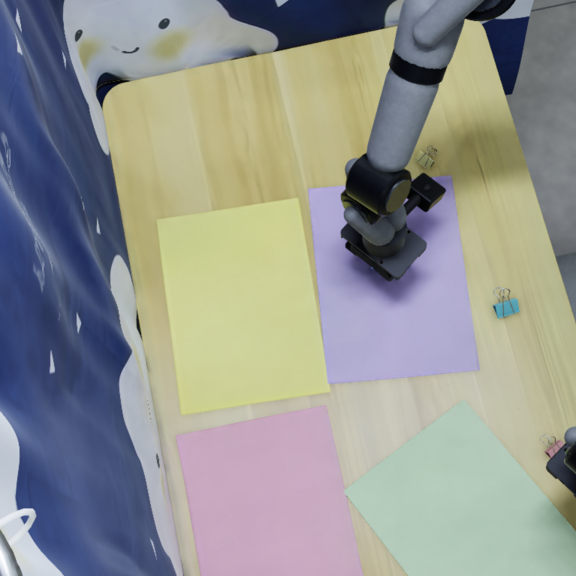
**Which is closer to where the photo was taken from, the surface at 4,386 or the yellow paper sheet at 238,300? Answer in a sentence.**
For the surface at 4,386 versus the yellow paper sheet at 238,300, closer to the camera is the surface at 4,386.

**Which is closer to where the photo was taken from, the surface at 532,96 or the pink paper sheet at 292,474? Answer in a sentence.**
For the surface at 532,96 versus the pink paper sheet at 292,474, closer to the camera is the pink paper sheet at 292,474.

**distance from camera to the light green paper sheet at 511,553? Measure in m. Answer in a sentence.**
The camera depth at the light green paper sheet at 511,553 is 1.51 m.

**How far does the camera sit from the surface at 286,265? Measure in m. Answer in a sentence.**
The camera's distance to the surface at 286,265 comes out to 1.65 m.

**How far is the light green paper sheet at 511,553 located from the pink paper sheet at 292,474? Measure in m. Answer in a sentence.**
A string stretched from the light green paper sheet at 511,553 to the pink paper sheet at 292,474 would measure 0.30 m.

